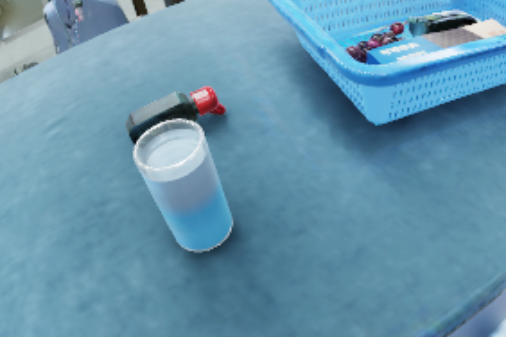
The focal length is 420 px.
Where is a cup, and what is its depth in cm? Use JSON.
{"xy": [173, 146], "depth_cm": 32.3}
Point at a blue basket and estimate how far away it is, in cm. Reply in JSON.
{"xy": [474, 74], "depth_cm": 40.3}
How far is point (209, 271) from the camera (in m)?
0.34
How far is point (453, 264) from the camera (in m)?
0.31
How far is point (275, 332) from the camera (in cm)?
29.6
